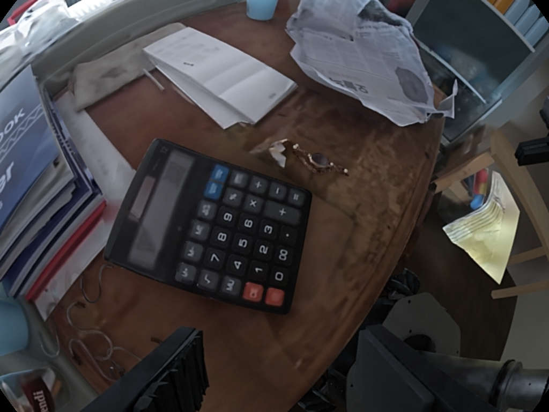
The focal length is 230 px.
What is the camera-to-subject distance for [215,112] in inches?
9.91

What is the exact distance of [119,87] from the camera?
0.25 m

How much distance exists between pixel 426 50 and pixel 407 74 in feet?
2.12

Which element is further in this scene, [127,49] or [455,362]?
[455,362]

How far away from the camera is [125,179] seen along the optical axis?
204mm

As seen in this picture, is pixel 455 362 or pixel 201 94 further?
pixel 455 362

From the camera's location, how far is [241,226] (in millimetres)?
195

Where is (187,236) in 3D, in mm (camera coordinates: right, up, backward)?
(-73, -26, -181)

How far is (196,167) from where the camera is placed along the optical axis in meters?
0.20

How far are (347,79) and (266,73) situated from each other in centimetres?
13.9

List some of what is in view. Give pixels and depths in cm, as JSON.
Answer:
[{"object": "black calculator", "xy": [209, 226], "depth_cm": 18.8}, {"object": "crumpled newspaper", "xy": [371, 58], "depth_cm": 37.7}, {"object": "grey cloth", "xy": [108, 75], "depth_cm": 23.9}]

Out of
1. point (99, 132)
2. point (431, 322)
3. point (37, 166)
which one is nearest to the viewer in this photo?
point (37, 166)

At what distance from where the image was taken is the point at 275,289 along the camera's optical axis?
0.608 feet

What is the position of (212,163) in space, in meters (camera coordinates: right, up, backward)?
(-0.059, 0.041, -0.208)

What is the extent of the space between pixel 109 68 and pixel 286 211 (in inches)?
13.64

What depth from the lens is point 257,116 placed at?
251 mm

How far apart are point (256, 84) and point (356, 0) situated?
1.157ft

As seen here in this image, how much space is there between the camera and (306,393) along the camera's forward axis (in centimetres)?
71.4
